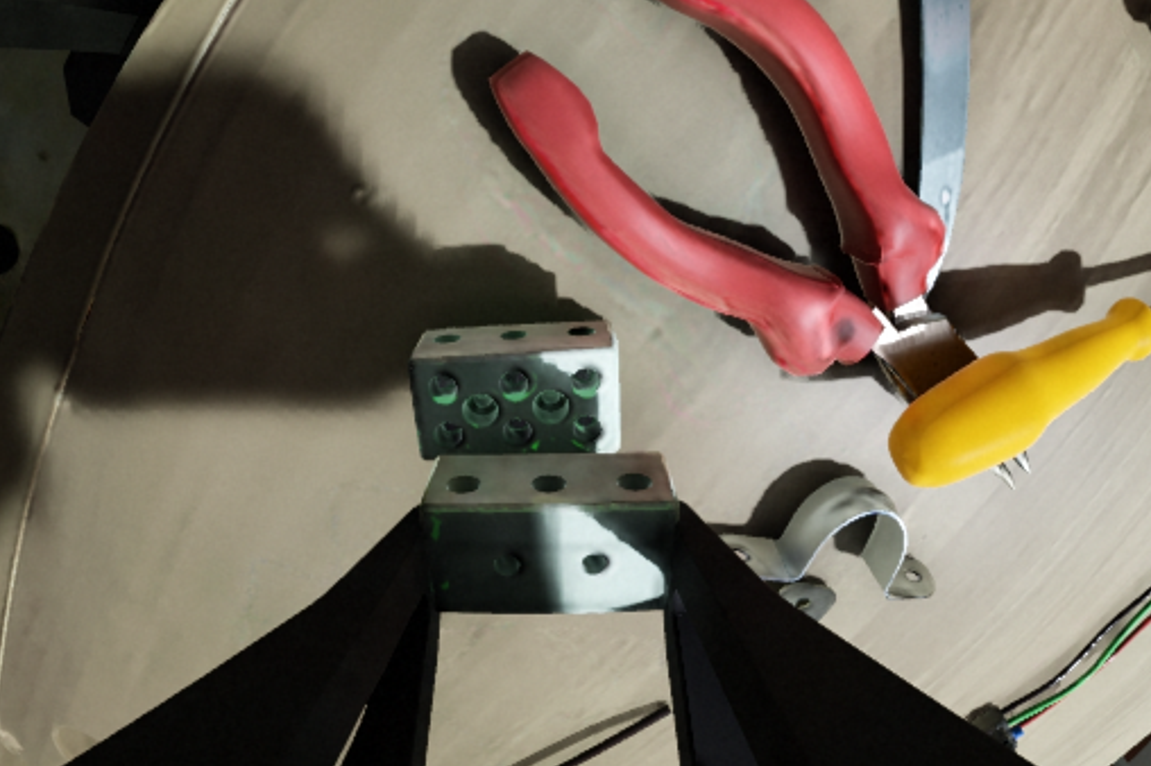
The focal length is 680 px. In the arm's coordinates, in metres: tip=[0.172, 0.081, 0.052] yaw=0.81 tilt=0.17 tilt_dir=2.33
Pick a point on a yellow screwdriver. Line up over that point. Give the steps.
Yellow screwdriver: pixel (1011, 395)
Spot straight below the gripper: (550, 433)
Offset right in the image ≈ 0.095 m
Offset up in the image ≈ 0.015 m
Image right, in the arm's axes = (cos(yaw), sin(yaw)) = (cos(0.81), sin(0.81)) = (0.689, 0.724)
Image up, in the arm's axes = (-sin(yaw), cos(yaw)) = (-0.724, 0.689)
Move = offset right · image right + offset up · image up = 0.095 · (0.689, 0.724) + 0.015 · (-0.724, 0.689) = (0.055, 0.079) m
Target = tip + move = (0.172, 0.081) + (0.055, 0.079) = (0.227, 0.160) m
Distance to move = √(0.055² + 0.079²) = 0.096 m
Lined up before the move (within 0.02 m)? 0.096 ≥ 0.02, so no
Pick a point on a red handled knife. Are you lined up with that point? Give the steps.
Red handled knife: pixel (945, 62)
Spot straight below the gripper: (550, 433)
Offset right in the image ≈ 0.091 m
Offset up in the image ≈ 0.081 m
Image right, in the arm's axes = (cos(yaw), sin(yaw)) = (cos(0.81), sin(0.81)) = (0.689, 0.724)
Image up, in the arm's axes = (-sin(yaw), cos(yaw)) = (-0.724, 0.689)
Move = offset right · image right + offset up · image up = 0.091 · (0.689, 0.724) + 0.081 · (-0.724, 0.689) = (0.004, 0.122) m
Target = tip + move = (0.172, 0.081) + (0.004, 0.122) = (0.176, 0.203) m
Distance to move = √(0.004² + 0.122²) = 0.122 m
Lined up (within 0.02 m)? 0.122 ≥ 0.02, so no
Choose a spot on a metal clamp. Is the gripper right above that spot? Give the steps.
Metal clamp: pixel (764, 558)
Spot straight below the gripper: (550, 433)
Offset right in the image ≈ 0.054 m
Offset up in the image ≈ -0.041 m
Image right, in the arm's axes = (cos(yaw), sin(yaw)) = (cos(0.81), sin(0.81)) = (0.689, 0.724)
Image up, in the arm's axes = (-sin(yaw), cos(yaw)) = (-0.724, 0.689)
Move = offset right · image right + offset up · image up = 0.054 · (0.689, 0.724) + (-0.041) · (-0.724, 0.689) = (0.067, 0.011) m
Target = tip + move = (0.172, 0.081) + (0.067, 0.011) = (0.239, 0.092) m
Distance to move = √(0.067² + 0.011²) = 0.068 m
Lined up (within 0.02 m)? 0.068 ≥ 0.02, so no
